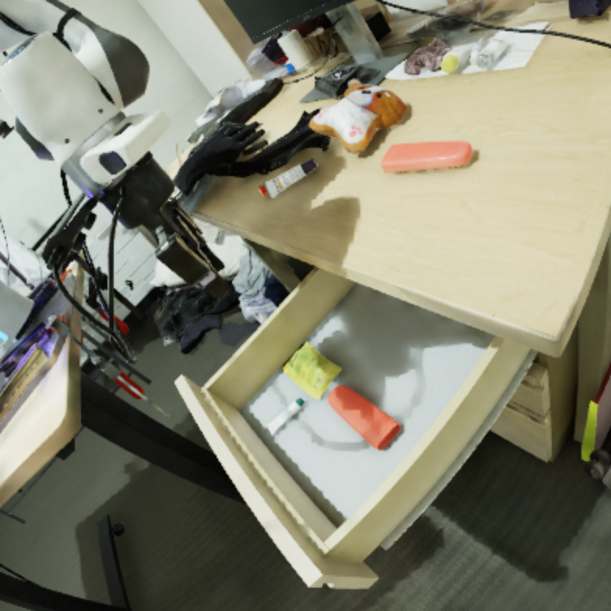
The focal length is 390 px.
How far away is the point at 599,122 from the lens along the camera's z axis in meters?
0.29

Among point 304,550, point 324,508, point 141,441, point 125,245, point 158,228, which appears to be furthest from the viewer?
point 125,245

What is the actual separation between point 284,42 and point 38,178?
163.5cm

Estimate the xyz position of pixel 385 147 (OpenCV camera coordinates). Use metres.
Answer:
(0.108, -0.206, 0.483)

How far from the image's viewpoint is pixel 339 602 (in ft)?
2.67

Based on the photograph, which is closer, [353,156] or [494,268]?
[494,268]

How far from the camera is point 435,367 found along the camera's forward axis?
1.639 ft

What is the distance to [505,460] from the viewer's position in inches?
32.81

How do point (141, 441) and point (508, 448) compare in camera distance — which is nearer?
point (141, 441)

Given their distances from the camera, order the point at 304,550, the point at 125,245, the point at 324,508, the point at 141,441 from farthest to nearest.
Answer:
the point at 125,245
the point at 141,441
the point at 324,508
the point at 304,550

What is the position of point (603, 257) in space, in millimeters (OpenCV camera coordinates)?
(299, -33, 315)

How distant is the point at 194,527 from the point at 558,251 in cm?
135.3

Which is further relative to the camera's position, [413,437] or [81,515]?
[81,515]

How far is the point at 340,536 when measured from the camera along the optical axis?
1.136ft

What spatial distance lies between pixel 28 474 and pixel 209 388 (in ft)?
0.99

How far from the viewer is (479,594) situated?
66.5 cm

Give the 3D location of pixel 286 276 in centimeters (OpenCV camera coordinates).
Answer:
(-7.6, -11.2, 152.9)

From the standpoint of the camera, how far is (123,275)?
2105 mm

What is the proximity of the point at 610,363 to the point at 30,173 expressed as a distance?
2453 mm

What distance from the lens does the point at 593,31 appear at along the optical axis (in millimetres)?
365

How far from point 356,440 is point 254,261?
1193 mm

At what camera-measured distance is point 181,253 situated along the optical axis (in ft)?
1.20

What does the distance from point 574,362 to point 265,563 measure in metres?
0.95
